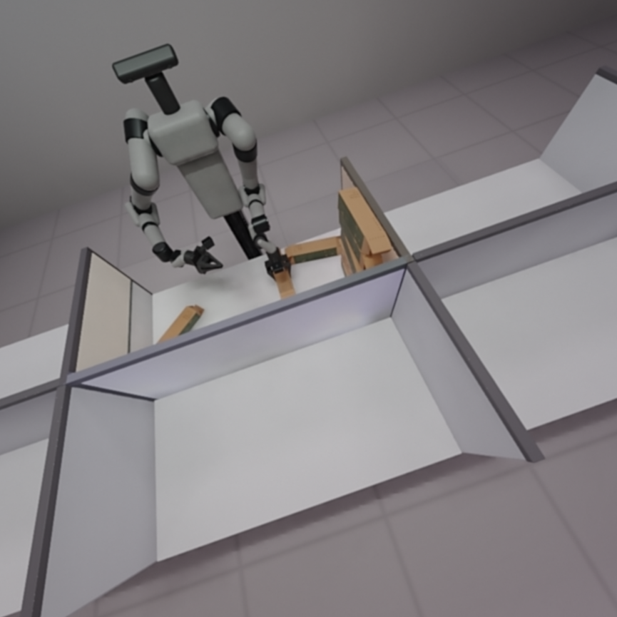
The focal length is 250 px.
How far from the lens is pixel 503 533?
118.9 cm

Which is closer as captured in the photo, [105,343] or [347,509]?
[105,343]

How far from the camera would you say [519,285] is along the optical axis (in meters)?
0.980

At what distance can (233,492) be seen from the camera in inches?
31.89

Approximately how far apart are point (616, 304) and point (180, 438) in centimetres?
163.8

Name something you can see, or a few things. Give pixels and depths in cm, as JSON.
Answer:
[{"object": "stacked carton", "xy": [361, 217], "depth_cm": 74.1}]

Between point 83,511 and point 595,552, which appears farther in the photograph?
point 595,552

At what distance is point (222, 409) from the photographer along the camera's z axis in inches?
37.01

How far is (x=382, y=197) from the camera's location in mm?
2327

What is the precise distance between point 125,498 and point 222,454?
28.0 centimetres

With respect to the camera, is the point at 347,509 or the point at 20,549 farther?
the point at 347,509

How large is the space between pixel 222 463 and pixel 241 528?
0.191 m

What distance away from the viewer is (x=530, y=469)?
1283 mm

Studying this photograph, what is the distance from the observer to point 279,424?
0.885 m

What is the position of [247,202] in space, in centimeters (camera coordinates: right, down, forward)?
(-26.6, -45.9, 111.7)

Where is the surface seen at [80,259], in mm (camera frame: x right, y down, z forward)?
(-818, -175, 923)

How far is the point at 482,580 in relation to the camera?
1.128m

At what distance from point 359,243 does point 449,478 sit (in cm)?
137.2
